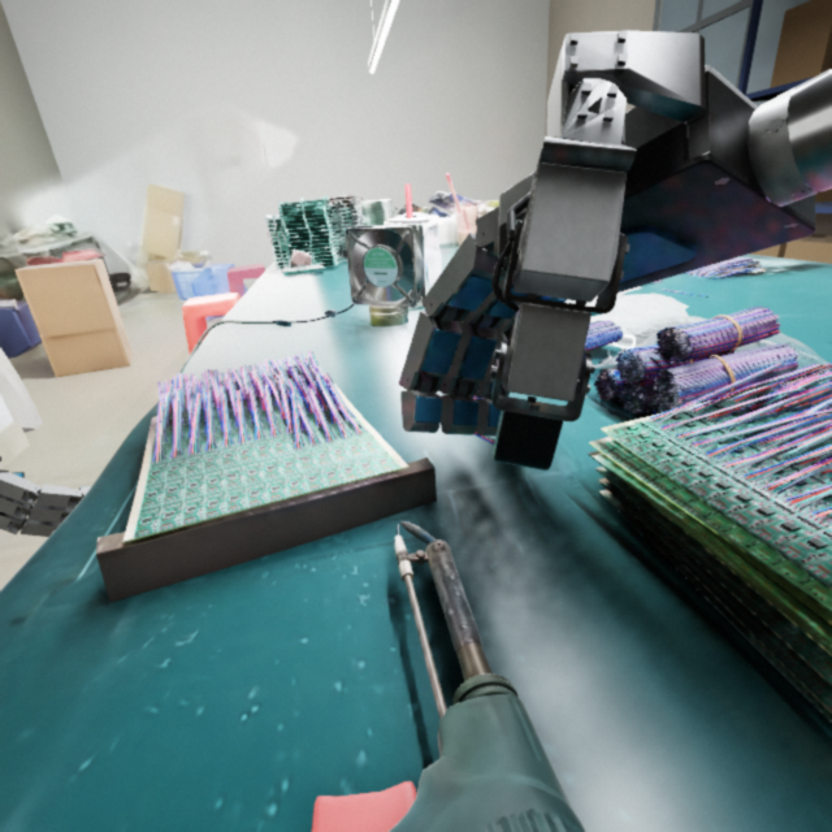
Would a 25 cm slot accommodate the silver cooling fan at pixel 377,254 widthwise? Reply YES or NO.
YES.

For my depth test, please say which of the dark green soldering gun and the silver cooling fan at pixel 377,254 is the farther object. Use a full sentence.
When the dark green soldering gun and the silver cooling fan at pixel 377,254 are compared by camera distance, the farther is the silver cooling fan.

How far off is the wired circuit boards at pixel 765,479 from the silver cooling fan at pixel 377,254? Use a full sentence.
The distance separating the silver cooling fan at pixel 377,254 and the wired circuit boards at pixel 765,479 is roughly 62.0 cm.

Estimate the distance between the camera and the wired circuit boards at pixel 765,479. Use a full sentence.
Looking through the camera, the wired circuit boards at pixel 765,479 are about 24.3 cm away.

Which is closer: the green circuit board panel at pixel 230,466, the dark brown bar? Use a full sentence.
Comparing the green circuit board panel at pixel 230,466 and the dark brown bar, the smaller distance from the camera belongs to the dark brown bar.

